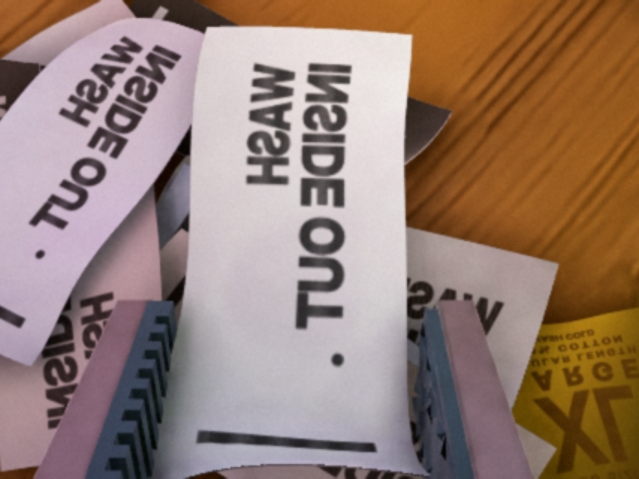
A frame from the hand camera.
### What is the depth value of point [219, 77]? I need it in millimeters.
136 mm.

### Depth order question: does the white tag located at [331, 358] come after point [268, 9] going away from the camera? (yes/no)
No.

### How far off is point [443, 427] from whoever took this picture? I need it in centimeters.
9.6 cm.

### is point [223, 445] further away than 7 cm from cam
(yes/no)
Yes.

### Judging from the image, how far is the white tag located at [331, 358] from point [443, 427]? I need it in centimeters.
2.6 cm.

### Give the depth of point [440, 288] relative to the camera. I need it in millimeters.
153 mm.

